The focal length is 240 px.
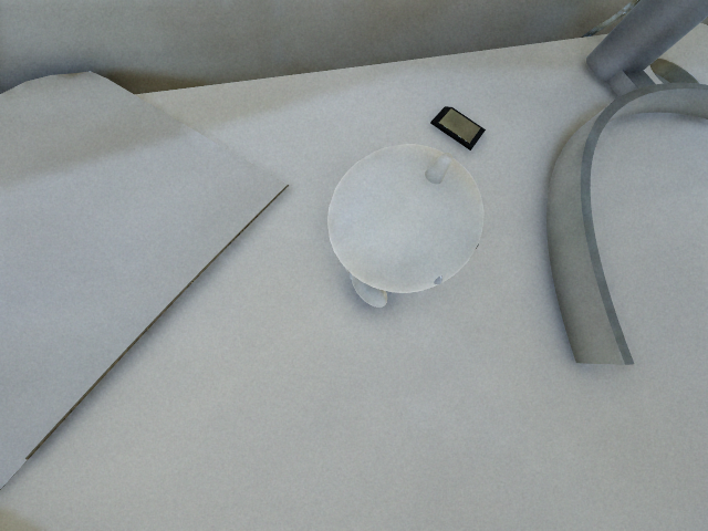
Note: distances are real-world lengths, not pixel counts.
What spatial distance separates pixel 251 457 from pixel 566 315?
0.502ft

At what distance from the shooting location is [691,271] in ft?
0.502

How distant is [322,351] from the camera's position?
98 mm

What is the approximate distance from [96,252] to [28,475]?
7.2cm

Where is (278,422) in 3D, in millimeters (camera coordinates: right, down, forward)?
(-28, 57, 87)

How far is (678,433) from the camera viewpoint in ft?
0.371

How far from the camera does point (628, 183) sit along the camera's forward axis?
0.174 metres

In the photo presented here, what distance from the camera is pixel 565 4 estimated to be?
0.233m

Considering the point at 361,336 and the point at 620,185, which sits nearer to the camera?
the point at 361,336

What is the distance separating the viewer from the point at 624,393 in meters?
0.115

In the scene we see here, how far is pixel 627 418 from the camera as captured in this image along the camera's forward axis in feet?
0.365

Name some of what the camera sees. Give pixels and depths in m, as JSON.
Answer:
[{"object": "memory card", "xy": [457, 129], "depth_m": 0.157}]

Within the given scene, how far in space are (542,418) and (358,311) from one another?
0.093m

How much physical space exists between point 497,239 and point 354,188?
0.354ft

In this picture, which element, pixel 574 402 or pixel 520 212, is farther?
pixel 520 212

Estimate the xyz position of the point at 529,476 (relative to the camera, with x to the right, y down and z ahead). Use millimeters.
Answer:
(70, 84, 96)

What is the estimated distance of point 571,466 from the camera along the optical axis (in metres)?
0.100
